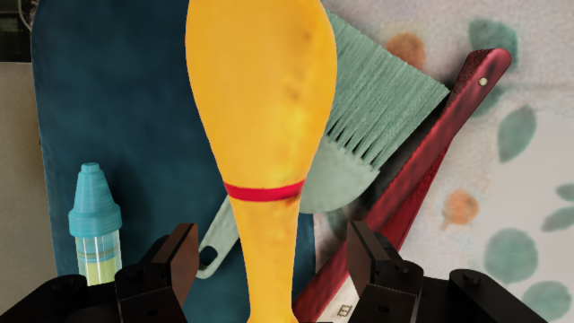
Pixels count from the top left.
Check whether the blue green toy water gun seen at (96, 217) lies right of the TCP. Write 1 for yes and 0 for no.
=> 0
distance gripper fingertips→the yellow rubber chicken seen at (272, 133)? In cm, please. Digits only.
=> 5
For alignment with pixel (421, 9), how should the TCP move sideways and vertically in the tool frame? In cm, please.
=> right by 8, then up by 11
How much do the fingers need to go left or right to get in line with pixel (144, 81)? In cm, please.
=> left by 8
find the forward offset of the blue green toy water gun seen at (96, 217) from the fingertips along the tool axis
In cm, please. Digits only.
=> 7
